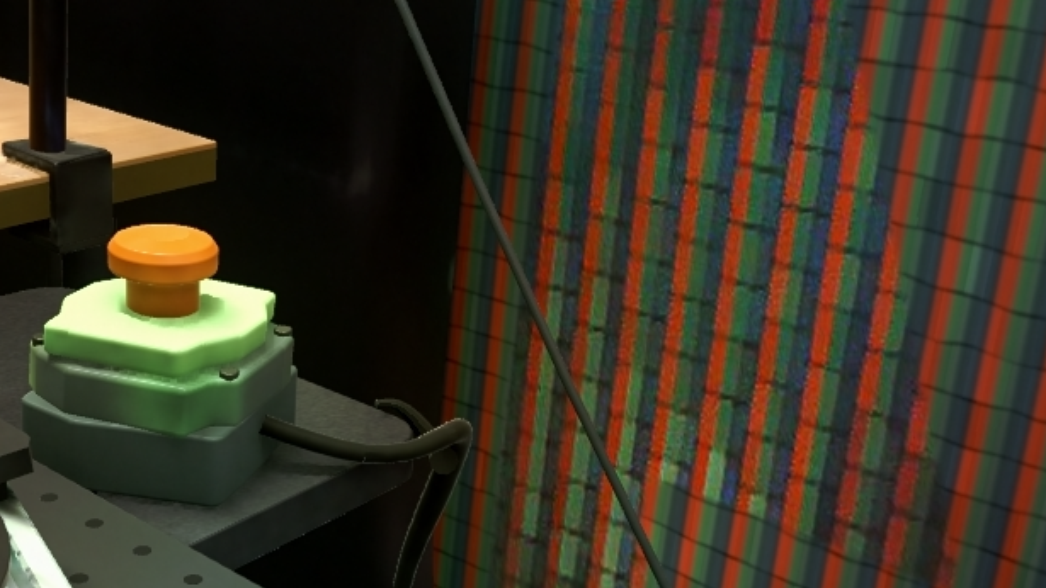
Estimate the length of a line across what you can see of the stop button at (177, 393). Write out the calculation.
Physical size: about 9.8 cm
Edge pixels: (64, 301), (263, 463)
Size in pixels = sqrt((263 - 64)^2 + (463 - 301)^2) = 257 px
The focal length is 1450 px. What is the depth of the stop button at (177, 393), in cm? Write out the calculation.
Depth = focal length * physical size / size in pixels = 1450 * 9.8 / 257 = 55.3 cm
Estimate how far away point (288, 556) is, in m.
1.277
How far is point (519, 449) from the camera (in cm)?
121.7
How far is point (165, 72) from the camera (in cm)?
118.5
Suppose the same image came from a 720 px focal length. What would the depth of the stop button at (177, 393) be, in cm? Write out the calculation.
Depth = focal length * physical size / size in pixels = 720 * 9.8 / 257 = 27.5 cm
